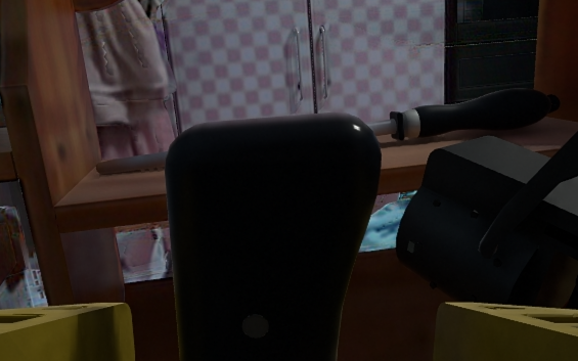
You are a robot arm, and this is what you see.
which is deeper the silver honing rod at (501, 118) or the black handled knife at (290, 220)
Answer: the silver honing rod
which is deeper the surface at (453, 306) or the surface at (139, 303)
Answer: the surface at (139, 303)
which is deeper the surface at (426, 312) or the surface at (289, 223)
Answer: the surface at (426, 312)
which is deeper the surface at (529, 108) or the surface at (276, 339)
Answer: the surface at (529, 108)
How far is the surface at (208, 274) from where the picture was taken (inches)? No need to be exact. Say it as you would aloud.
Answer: three inches
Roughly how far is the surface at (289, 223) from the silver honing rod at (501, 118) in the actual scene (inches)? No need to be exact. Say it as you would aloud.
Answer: twelve inches
